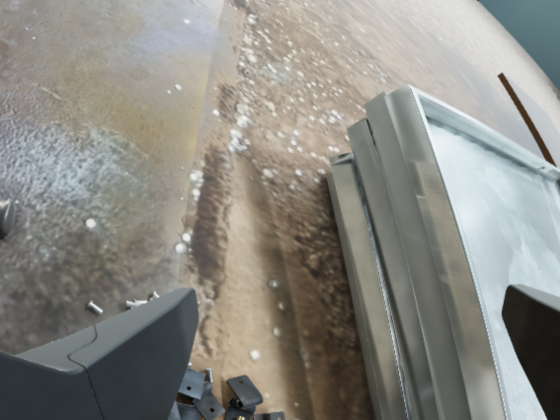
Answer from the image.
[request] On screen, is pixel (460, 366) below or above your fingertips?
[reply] below
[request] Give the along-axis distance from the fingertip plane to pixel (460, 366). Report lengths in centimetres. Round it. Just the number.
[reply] 12
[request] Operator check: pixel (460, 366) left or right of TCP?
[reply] right
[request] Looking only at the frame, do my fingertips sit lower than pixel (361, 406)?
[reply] no
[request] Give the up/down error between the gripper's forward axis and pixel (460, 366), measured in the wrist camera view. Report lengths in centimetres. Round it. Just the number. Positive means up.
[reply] -12
